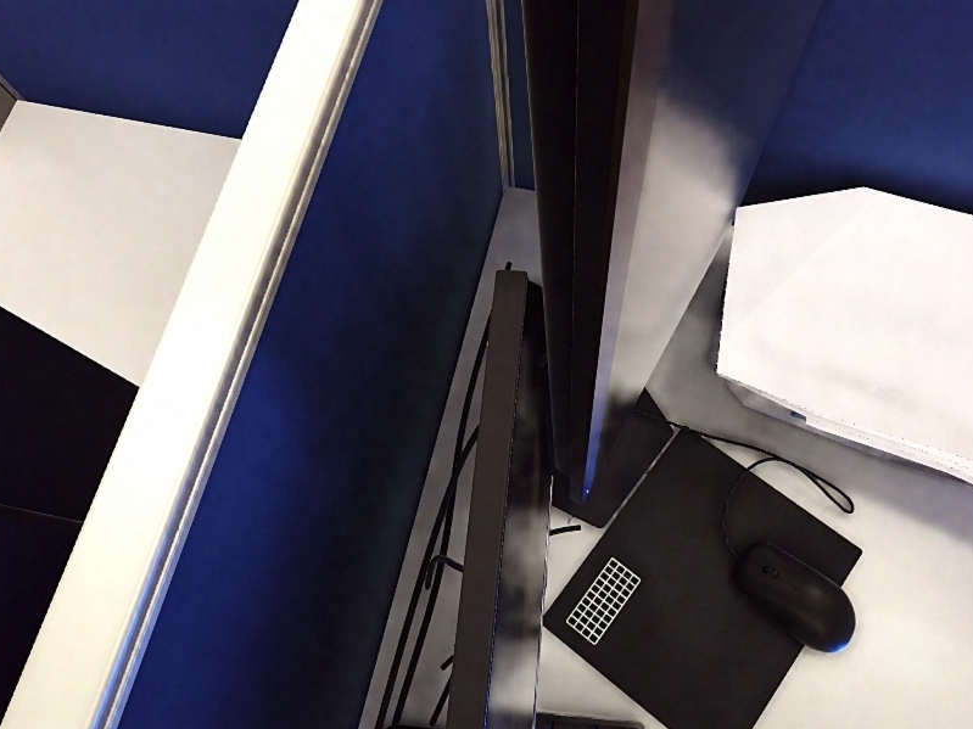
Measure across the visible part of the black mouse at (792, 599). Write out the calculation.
Real span ~ 6.0 cm
Endpoints: (775, 621), (817, 570)
Span in pixels = sqrt((817 - 775)**2 + (621 - 570)**2) = 66 px
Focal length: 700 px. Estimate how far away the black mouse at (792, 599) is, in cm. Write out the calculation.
Depth = focal length * real span / span in pixels = 700 * 6.0 / 66 = 63.6 cm
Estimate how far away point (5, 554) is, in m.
0.434
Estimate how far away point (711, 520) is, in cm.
69.3
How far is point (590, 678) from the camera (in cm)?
65.5
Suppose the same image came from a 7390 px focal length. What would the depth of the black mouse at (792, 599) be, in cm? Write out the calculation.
Depth = focal length * real span / span in pixels = 7390 * 6.0 / 66 = 671.8 cm
